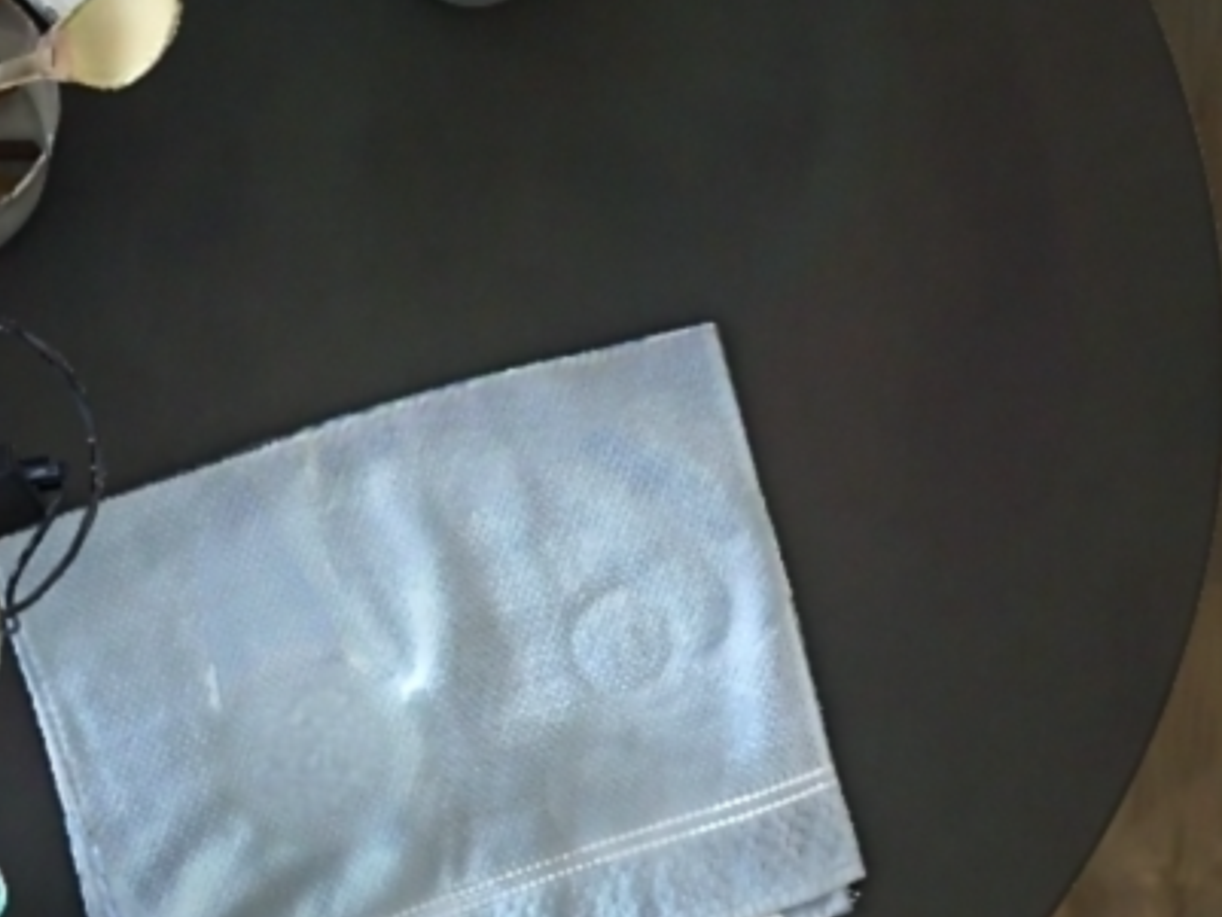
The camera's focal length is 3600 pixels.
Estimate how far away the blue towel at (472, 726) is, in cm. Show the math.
Real size ≈ 42.3 cm
Edges: (67, 833), (804, 640)
Size in the image = √((804 − 67)² + (833 − 640)²) = 762 px
Distance = focal length × real size / size in the image = 3600 × 42.3 / 762 = 199.8 cm
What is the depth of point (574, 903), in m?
1.987
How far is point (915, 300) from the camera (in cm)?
203.5
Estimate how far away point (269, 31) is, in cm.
199.2
